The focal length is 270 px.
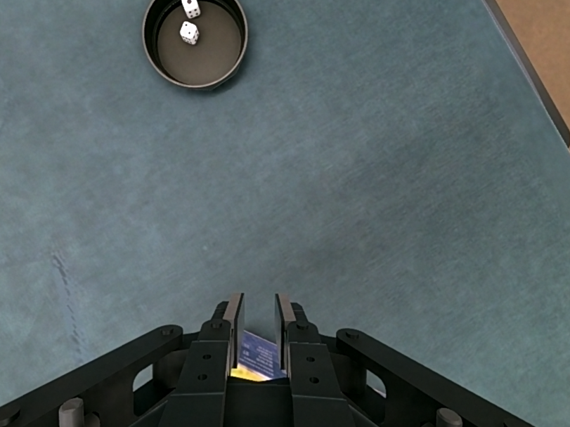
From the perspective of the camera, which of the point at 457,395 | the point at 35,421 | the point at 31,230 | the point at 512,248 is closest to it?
the point at 35,421

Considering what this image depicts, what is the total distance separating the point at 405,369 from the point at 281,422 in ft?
0.14

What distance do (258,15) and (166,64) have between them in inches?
3.48

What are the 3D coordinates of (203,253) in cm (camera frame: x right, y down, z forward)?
(-7.4, 3.6, 23.0)

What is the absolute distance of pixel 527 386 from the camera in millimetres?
266

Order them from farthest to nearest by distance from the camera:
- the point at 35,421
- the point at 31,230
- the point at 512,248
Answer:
the point at 512,248, the point at 31,230, the point at 35,421

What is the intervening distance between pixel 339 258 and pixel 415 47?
190 mm

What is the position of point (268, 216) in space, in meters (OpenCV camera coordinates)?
(-0.017, 0.003, 0.234)

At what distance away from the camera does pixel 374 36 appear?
23.4 cm

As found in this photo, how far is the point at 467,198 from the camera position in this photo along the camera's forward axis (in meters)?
0.25

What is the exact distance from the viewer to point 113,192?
0.22 m

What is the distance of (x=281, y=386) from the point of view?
0.08 m

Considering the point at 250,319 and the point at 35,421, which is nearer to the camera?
the point at 35,421

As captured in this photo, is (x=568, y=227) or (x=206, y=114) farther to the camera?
(x=568, y=227)

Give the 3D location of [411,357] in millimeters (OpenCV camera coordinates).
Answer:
(110, 128, 254)

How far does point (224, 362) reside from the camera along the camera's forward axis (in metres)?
0.07

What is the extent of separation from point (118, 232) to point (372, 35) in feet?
0.91

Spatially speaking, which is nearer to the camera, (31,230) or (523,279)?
(31,230)

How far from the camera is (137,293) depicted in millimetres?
226

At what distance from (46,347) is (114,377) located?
0.23 m

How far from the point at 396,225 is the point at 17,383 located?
37.3 cm

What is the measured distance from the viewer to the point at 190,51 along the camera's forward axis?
0.21 metres

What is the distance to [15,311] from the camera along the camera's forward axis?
215mm
